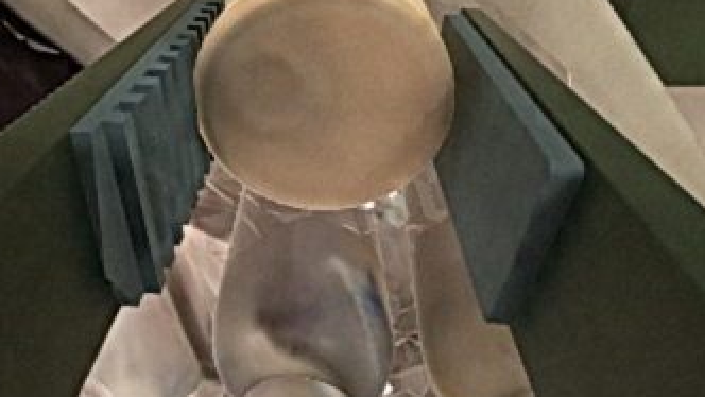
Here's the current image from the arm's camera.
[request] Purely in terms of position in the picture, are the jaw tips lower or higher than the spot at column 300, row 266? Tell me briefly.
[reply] In the picture, the jaw tips appear higher than the spot at column 300, row 266.
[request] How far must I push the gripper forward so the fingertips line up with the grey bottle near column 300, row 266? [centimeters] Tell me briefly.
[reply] 1.1 centimeters in the pointing direction.
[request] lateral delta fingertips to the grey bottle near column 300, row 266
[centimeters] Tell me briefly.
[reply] About 0.6 centimeters left.
